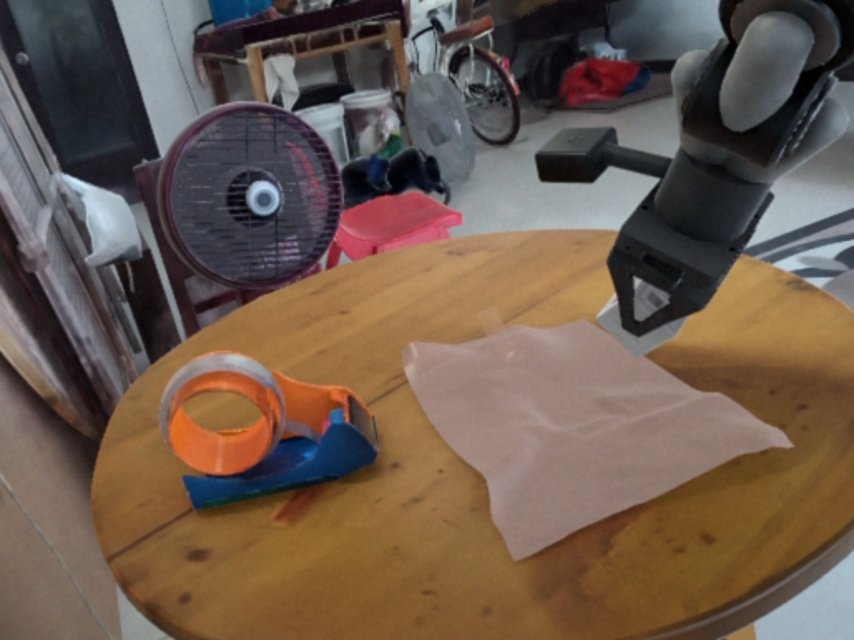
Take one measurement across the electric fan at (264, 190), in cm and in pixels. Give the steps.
True size ~ 30.7 cm
Edge pixels: (166, 234), (335, 159)
Size in the image = sqrt((335 - 166)**2 + (234 - 159)**2) = 185 px
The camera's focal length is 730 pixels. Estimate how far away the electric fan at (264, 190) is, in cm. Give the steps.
Distance = focal length * true size / size in the image = 730 * 30.7 / 185 = 121.1 cm
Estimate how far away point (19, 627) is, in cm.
81.9
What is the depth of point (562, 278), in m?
0.779
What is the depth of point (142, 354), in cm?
228.6
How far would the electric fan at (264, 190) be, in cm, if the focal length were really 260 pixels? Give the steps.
Distance = focal length * true size / size in the image = 260 * 30.7 / 185 = 43.1 cm
